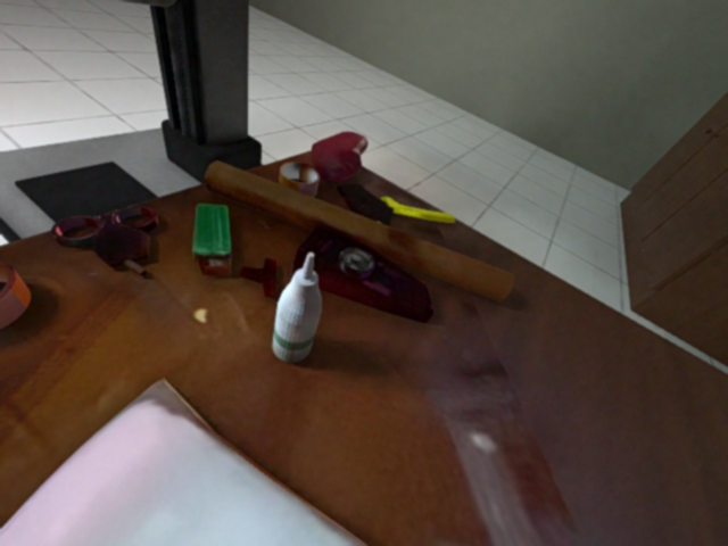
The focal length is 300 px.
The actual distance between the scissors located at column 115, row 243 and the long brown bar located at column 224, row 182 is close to 4 in.
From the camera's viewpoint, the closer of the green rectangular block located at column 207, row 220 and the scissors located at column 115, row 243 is the scissors.
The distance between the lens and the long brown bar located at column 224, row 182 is 11 in.
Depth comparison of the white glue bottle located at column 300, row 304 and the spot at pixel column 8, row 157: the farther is the spot at pixel column 8, row 157.
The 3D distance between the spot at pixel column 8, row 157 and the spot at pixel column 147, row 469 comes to 29 in.
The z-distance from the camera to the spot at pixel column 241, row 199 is 11 in.
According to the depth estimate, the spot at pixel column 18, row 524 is 4 in from the camera.
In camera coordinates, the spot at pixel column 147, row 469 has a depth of 5 in.
